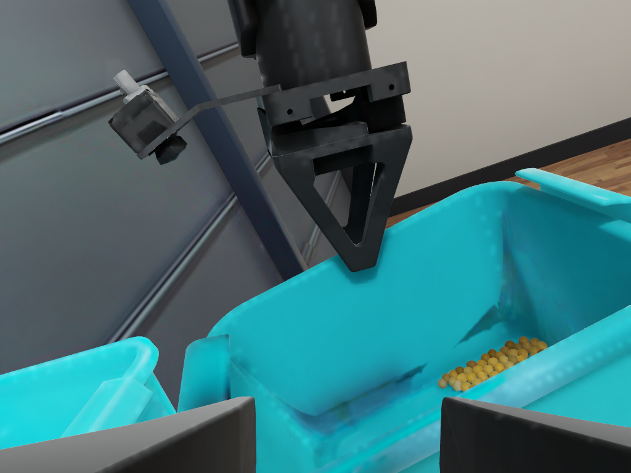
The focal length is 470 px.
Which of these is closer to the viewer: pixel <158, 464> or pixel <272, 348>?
pixel <158, 464>
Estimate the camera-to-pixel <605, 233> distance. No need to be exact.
around 7 inches
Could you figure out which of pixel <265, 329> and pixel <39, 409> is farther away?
pixel <39, 409>
